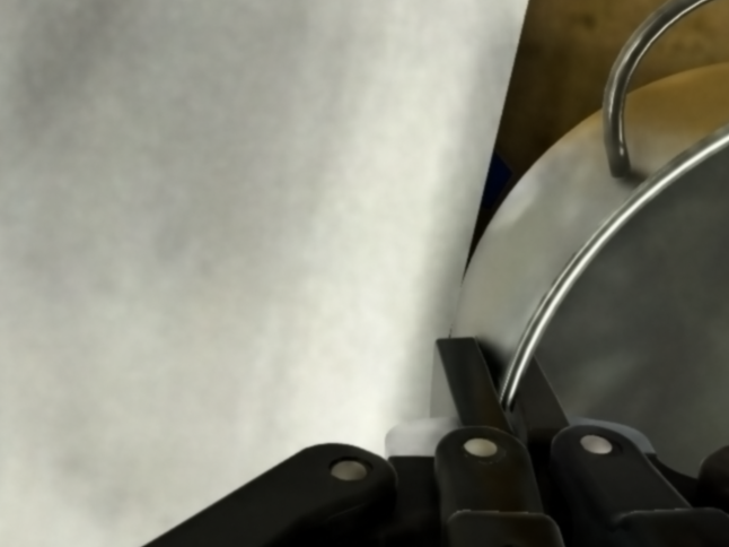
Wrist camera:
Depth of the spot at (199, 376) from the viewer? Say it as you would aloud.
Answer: two hundred nine millimetres
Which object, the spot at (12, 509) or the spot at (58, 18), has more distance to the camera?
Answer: the spot at (12, 509)
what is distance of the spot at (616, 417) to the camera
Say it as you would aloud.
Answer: two hundred eight millimetres
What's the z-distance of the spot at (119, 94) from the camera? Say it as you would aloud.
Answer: one hundred eighty-eight millimetres
